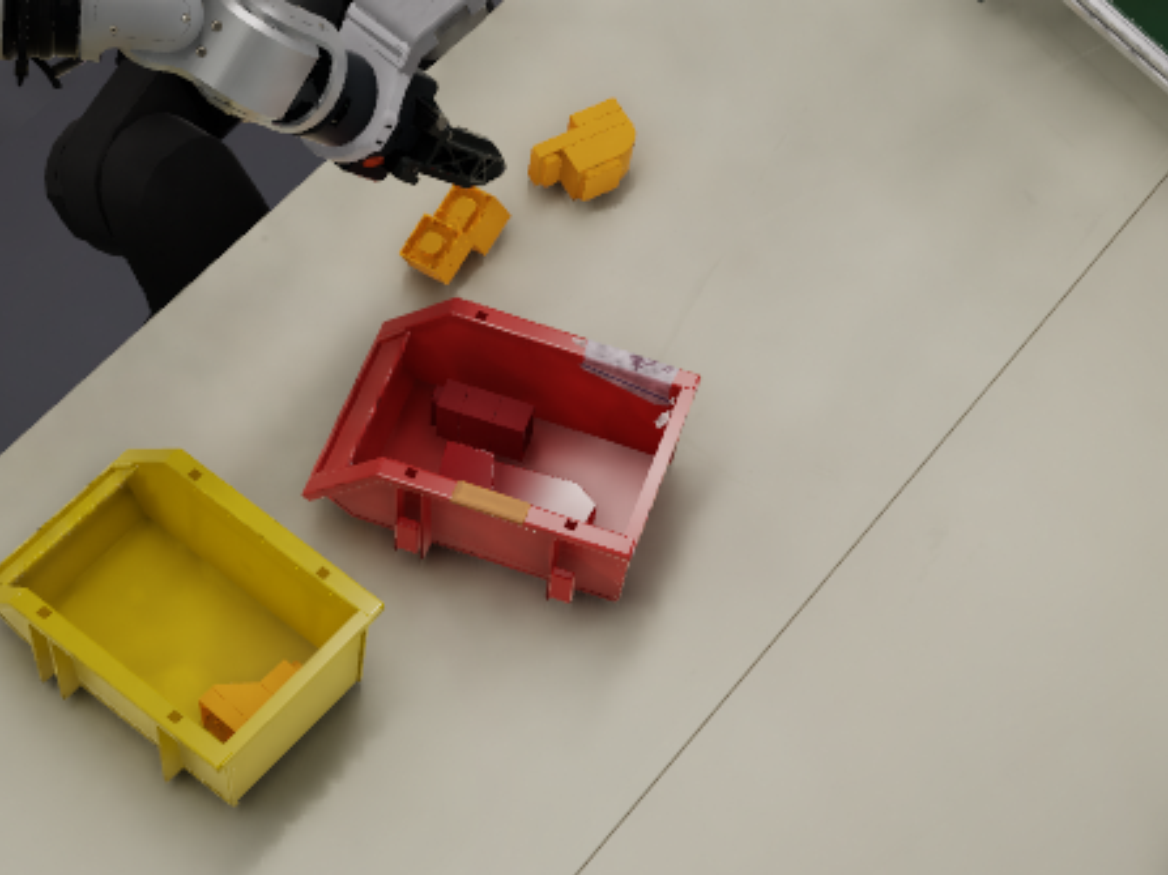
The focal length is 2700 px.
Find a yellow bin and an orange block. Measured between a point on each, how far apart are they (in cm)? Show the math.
Yellow bin: at (145, 643), depth ~ 141.9 cm
Orange block: at (453, 231), depth ~ 154.6 cm
Gap in the image plane ~ 27.1 cm
Depth gap = 154.6 - 141.9 = 12.7 cm
Straight-line distance = sqrt(gap in the image plane**2 + depth gap**2) = sqrt(27.1**2 + 12.7**2) = 29.9 cm
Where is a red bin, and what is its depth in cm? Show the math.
Pixel: (395, 476)
Opposite edges: (462, 553), (537, 324)
Size in the image = sqrt((537 - 462)**2 + (553 - 324)**2) = 241 px
Physical size ~ 13.1 cm
Distance = focal length * physical size / size in the image = 2700 * 13.1 / 241 = 146.8 cm
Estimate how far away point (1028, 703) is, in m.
1.469
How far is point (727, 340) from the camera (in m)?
1.567
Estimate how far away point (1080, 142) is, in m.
1.675
